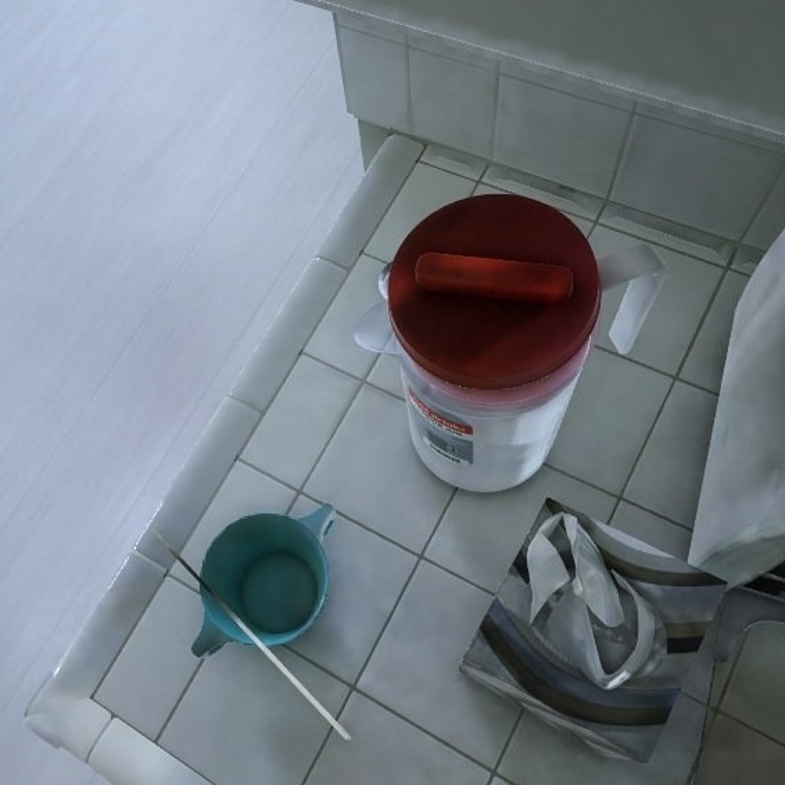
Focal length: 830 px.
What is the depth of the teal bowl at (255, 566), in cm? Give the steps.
Actual size ≈ 8.8 cm
Edge pixels: (242, 517), (324, 603)
Size in pixels = √((324 - 242)² + (603 - 517)²) = 119 px
Depth = focal length × actual size / size in pixels = 830 × 8.8 / 119 = 61.4 cm
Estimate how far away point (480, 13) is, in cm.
20.3
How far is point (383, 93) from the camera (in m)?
0.77
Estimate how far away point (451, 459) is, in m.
0.60
